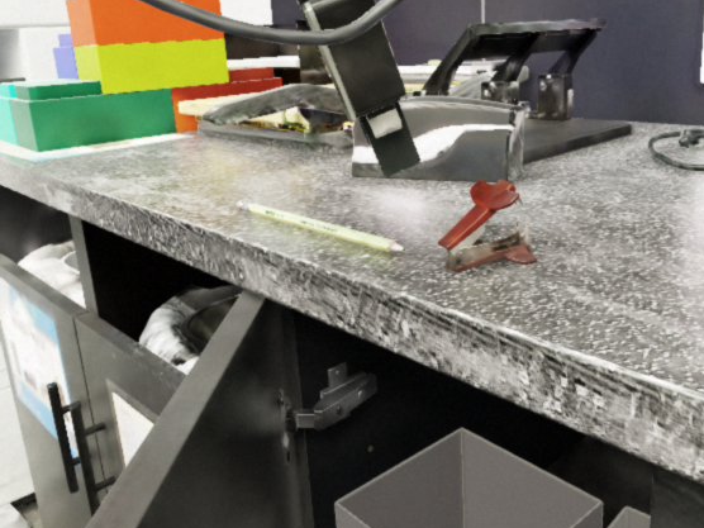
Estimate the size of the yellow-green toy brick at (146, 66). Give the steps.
True size ≈ 20.7 cm
Edge pixels: (77, 70), (226, 63)
Apparent size = √((226 − 77)² + (70 − 63)²) = 149 px
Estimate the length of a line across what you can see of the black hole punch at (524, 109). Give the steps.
True size ≈ 13.8 cm
Edge pixels: (500, 22), (538, 160)
Apparent size = √((538 − 500)² + (160 − 22)²) = 143 px
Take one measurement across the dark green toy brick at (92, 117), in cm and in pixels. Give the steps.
True size ≈ 8.6 cm
Edge pixels: (88, 80), (95, 144)
Apparent size = √((95 − 88)² + (144 − 80)²) = 64 px
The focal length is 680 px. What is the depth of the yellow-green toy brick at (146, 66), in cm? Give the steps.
Depth = focal length × true size / apparent size = 680 × 20.7 / 149 = 94.5 cm
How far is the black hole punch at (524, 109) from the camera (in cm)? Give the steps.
Depth = focal length × true size / apparent size = 680 × 13.8 / 143 = 65.6 cm
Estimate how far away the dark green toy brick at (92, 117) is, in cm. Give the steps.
Depth = focal length × true size / apparent size = 680 × 8.6 / 64 = 91.4 cm
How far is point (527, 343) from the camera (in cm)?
29.7
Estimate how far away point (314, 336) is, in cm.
52.1
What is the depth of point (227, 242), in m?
0.47
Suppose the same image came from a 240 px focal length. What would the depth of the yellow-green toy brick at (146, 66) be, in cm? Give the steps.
Depth = focal length × true size / apparent size = 240 × 20.7 / 149 = 33.3 cm
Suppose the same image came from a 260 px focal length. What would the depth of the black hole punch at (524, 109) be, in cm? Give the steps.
Depth = focal length × true size / apparent size = 260 × 13.8 / 143 = 25.1 cm
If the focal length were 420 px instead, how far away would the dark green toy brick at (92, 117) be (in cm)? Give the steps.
Depth = focal length × true size / apparent size = 420 × 8.6 / 64 = 56.4 cm
